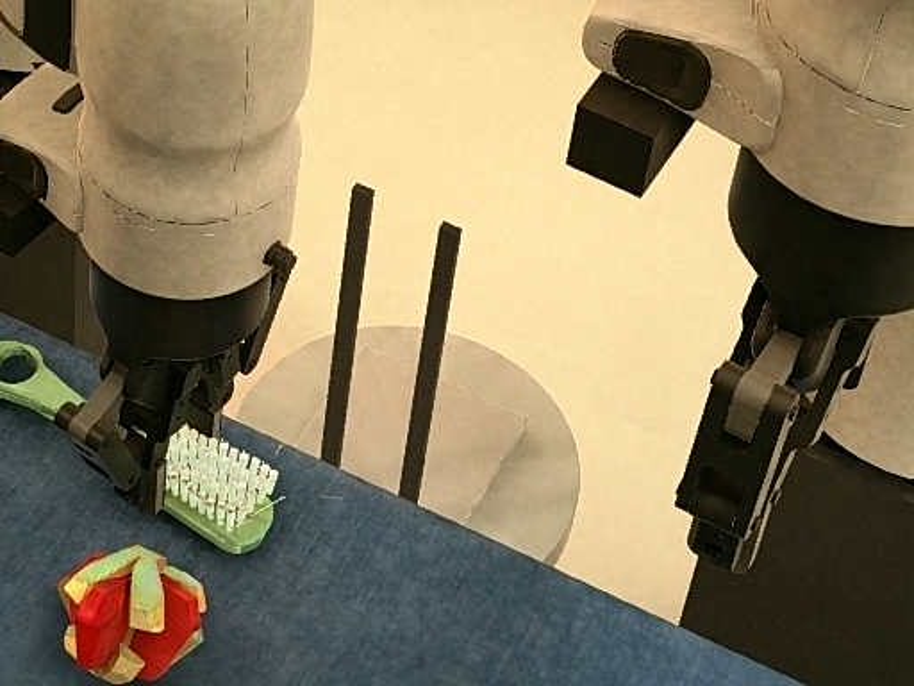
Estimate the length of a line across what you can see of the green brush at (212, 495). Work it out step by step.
True span ~ 4.1 cm
Opposite edges: (196, 530), (236, 448)
Span in the image = sqrt((236 - 196)**2 + (530 - 448)**2) = 91 px
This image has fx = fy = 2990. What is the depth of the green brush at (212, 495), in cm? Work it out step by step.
Depth = focal length * true span / span in the image = 2990 * 4.1 / 91 = 134.7 cm
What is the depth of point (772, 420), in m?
0.880
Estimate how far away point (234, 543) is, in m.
1.321
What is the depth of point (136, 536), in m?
1.331
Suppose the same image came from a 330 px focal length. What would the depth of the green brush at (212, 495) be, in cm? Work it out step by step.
Depth = focal length * true span / span in the image = 330 * 4.1 / 91 = 14.9 cm
